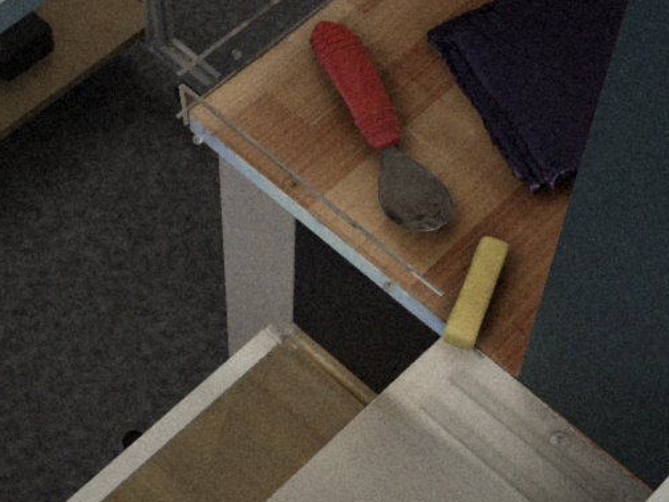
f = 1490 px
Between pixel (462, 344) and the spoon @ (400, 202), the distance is 8.0 cm.
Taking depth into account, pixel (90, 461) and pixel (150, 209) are 26.0 cm apart.
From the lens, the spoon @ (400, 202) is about 68.0 cm away.
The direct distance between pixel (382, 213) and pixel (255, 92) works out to 9.1 cm.
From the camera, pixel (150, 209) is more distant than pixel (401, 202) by 71.6 cm.
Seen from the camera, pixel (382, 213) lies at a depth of 67.9 cm.
